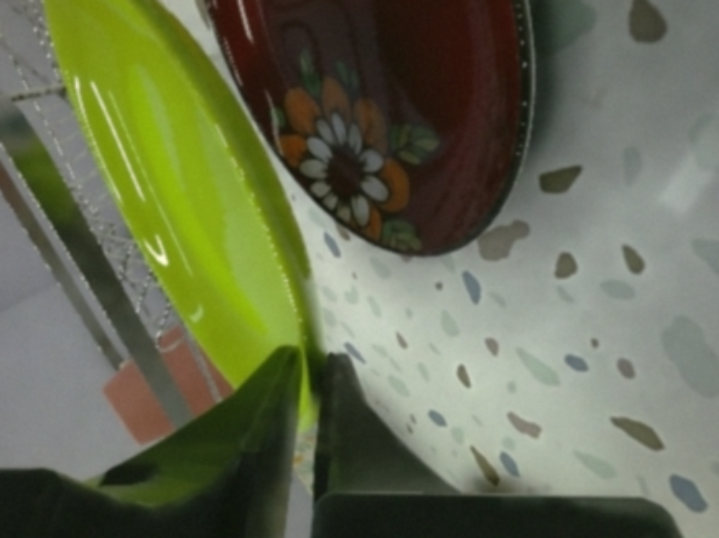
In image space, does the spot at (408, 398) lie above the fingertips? no
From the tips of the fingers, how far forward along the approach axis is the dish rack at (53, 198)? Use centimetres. 10.4 cm
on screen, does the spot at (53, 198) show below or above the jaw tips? above
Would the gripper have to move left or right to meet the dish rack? left
